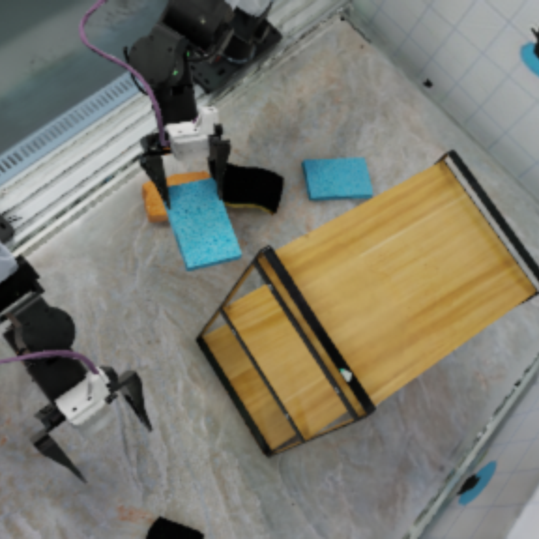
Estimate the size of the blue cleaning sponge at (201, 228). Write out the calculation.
Physical size ≈ 12.1 cm
Endpoints: (186, 183), (214, 265)
Size in pixels = sqrt((214 - 186)^2 + (265 - 183)^2) = 87 px
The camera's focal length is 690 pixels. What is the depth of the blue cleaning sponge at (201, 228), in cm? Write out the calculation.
Distance = focal length * physical size / size in pixels = 690 * 12.1 / 87 = 96.0 cm
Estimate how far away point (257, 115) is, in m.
1.238
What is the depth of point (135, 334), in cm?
103.5
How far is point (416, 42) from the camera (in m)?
1.374
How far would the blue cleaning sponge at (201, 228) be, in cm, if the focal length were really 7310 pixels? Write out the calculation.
Distance = focal length * physical size / size in pixels = 7310 * 12.1 / 87 = 1016.7 cm
